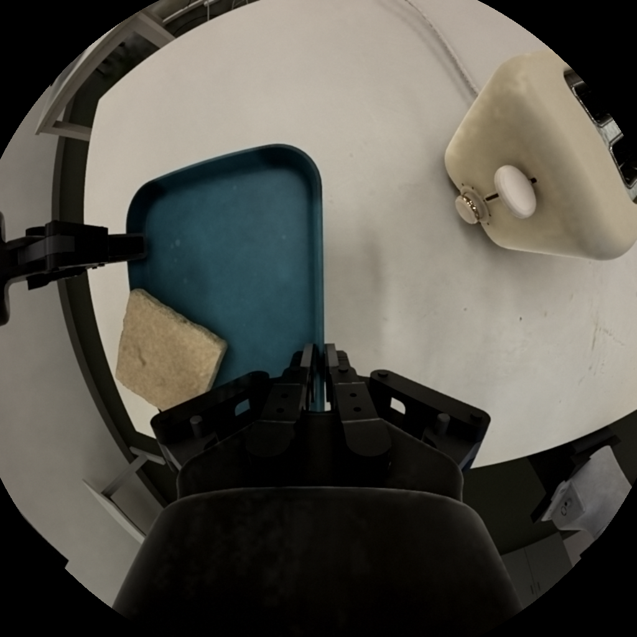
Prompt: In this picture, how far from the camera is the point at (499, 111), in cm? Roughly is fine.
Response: 7 cm

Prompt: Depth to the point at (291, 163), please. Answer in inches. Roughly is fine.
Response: 5 in

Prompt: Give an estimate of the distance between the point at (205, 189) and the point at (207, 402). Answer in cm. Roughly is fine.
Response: 15 cm

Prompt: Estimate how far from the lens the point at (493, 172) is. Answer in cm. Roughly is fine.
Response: 12 cm

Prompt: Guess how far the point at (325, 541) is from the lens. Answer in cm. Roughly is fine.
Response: 2 cm

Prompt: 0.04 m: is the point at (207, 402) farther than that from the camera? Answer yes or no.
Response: yes

